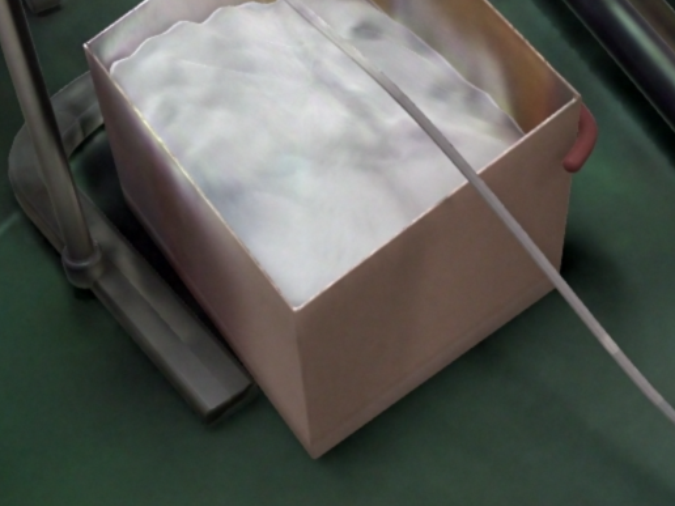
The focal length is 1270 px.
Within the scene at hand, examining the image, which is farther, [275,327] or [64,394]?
[64,394]

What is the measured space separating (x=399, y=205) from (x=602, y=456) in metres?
0.27

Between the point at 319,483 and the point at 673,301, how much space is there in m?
0.37

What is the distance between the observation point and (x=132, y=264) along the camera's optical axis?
1.17 m

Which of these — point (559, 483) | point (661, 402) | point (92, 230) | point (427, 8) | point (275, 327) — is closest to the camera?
point (661, 402)

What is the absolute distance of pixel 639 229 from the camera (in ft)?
3.96

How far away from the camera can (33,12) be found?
146.4 cm

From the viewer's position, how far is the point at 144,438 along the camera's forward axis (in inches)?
42.76

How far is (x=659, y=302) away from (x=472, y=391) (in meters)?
0.20

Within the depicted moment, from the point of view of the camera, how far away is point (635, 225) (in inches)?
47.68

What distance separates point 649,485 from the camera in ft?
3.38

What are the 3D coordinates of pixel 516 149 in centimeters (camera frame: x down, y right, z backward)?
(-7.9, 13.7, -97.1)

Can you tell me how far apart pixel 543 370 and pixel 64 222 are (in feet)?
1.44

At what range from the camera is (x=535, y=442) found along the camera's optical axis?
106.2 cm

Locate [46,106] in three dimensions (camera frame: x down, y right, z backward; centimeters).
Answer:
(-11.6, -23.1, -101.4)

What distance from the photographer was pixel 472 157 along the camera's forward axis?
3.419 feet

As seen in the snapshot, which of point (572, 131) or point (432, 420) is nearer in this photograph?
point (572, 131)

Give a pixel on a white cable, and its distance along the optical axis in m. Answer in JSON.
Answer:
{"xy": [603, 340], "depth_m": 0.908}
